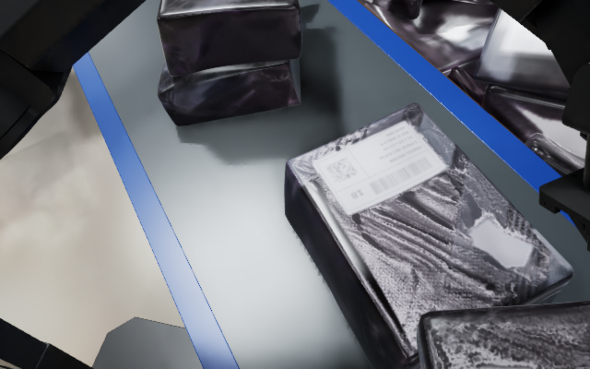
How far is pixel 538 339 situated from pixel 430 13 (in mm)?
872

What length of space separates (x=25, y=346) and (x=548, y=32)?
696 mm

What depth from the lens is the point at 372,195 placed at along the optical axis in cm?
63.3

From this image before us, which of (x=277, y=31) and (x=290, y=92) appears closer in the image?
(x=277, y=31)

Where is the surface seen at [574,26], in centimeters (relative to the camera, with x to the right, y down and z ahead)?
(17.6, -9.9, 30.9)

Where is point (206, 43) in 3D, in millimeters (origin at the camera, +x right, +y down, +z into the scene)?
(-139, -219, 768)

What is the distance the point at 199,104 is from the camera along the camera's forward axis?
0.863 meters

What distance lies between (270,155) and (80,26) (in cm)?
49.1

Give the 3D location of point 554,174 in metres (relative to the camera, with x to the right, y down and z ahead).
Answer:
(0.397, -0.015, 0.753)

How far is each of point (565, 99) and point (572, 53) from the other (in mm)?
597

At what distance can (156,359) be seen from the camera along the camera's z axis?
1.361 m

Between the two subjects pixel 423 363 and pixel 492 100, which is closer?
pixel 423 363

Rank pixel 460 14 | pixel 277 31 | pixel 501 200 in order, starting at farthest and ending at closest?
pixel 460 14 > pixel 277 31 > pixel 501 200

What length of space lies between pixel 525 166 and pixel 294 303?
41.6 cm

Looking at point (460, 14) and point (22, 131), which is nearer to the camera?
point (22, 131)

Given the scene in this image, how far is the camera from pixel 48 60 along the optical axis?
39.5cm

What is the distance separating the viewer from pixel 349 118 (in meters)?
0.873

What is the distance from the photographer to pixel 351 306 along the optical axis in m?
0.609

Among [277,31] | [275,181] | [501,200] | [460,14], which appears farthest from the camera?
[460,14]

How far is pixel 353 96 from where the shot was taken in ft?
2.961

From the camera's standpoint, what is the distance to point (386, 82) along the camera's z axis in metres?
0.912

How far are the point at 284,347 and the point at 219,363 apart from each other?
8.8 cm

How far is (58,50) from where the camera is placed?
39.1cm
